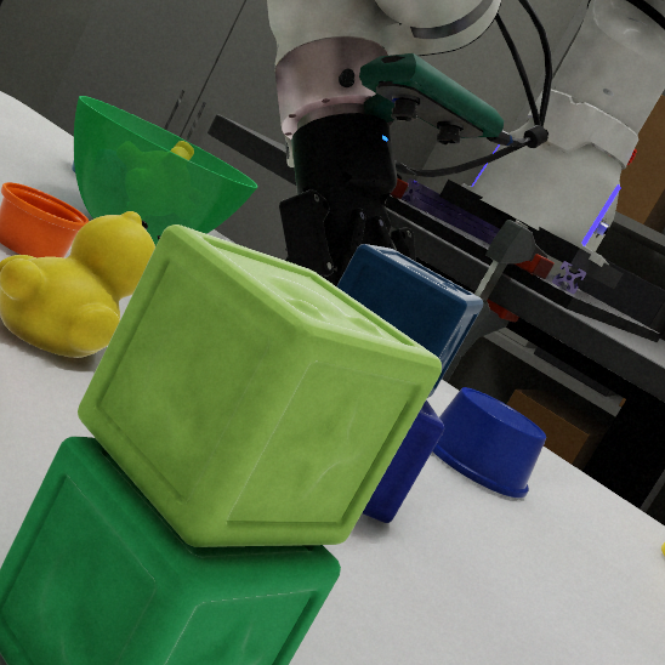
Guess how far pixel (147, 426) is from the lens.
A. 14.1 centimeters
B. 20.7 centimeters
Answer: B
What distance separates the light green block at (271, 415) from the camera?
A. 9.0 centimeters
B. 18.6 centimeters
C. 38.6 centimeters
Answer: B
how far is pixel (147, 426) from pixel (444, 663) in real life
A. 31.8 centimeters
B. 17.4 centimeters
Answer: B
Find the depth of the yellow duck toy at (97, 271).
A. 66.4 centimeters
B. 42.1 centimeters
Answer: B
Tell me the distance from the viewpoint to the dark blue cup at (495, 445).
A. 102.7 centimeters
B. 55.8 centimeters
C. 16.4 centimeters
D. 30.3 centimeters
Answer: B
